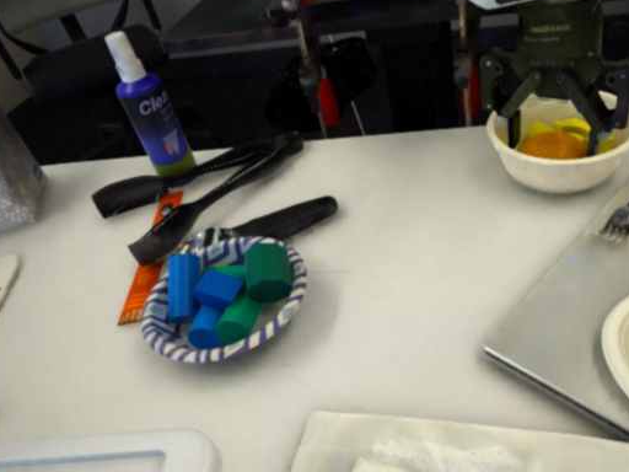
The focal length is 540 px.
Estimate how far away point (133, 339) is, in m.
0.506
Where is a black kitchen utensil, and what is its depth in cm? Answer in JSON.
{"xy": [264, 159], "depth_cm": 66.7}
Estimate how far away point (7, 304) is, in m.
0.575
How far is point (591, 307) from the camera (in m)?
0.426
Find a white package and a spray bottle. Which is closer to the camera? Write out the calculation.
White package: pixel (335, 450), depth ~ 36.2 cm
Spray bottle: pixel (171, 139), depth ~ 66.1 cm
Comparison: 36.2 < 66.1
Answer: white package
